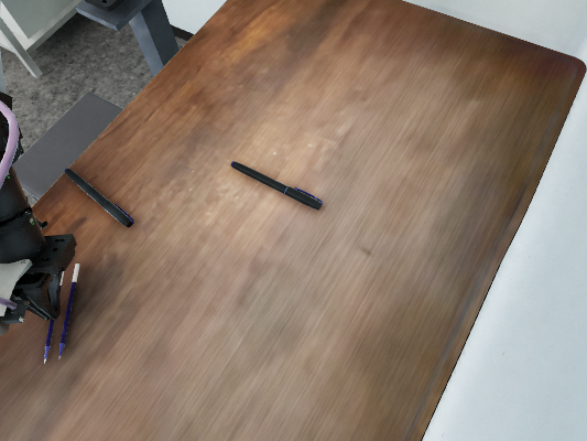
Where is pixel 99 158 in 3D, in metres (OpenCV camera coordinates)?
(-0.299, -0.096, 0.696)

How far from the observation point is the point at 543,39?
3.499 feet

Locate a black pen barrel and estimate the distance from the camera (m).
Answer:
(280, 187), 0.640 m

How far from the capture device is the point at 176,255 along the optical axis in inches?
24.21

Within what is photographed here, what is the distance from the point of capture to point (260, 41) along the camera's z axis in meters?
0.79

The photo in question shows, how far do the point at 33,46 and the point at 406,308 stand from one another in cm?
183.8

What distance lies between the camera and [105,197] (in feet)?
2.14

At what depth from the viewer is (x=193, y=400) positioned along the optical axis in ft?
1.74

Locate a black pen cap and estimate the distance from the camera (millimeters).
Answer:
(301, 199), 629 millimeters

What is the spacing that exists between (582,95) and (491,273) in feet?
1.03

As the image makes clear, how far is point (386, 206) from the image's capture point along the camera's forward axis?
63.0 cm

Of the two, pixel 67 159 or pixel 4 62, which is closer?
pixel 67 159

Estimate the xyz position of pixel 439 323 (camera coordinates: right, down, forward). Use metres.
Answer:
(0.177, 0.125, 0.554)

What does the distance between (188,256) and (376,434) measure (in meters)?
0.32

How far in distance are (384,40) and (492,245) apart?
0.40 metres

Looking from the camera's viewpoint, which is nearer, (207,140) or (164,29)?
(207,140)

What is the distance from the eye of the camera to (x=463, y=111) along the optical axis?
0.69 m

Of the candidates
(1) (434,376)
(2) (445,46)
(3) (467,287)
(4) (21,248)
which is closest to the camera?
(4) (21,248)

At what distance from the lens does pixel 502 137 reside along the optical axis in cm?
67.0
